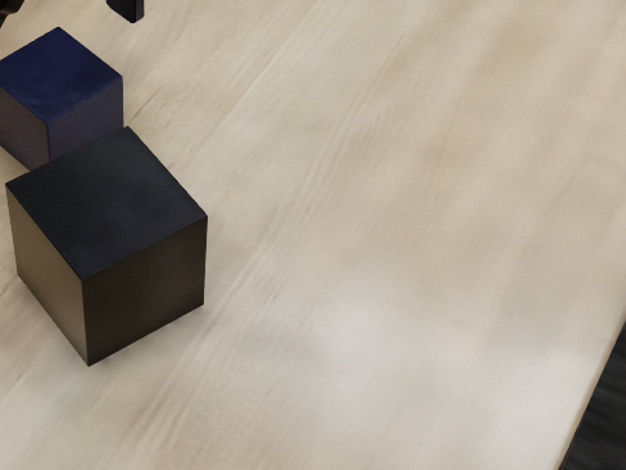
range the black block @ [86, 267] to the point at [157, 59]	213 mm
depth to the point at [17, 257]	624 mm
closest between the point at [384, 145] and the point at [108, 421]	the point at [108, 421]
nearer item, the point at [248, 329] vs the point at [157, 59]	the point at [248, 329]
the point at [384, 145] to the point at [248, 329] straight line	145 mm
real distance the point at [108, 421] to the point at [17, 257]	94 mm
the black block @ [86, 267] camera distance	561 mm
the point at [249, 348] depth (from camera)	625 mm
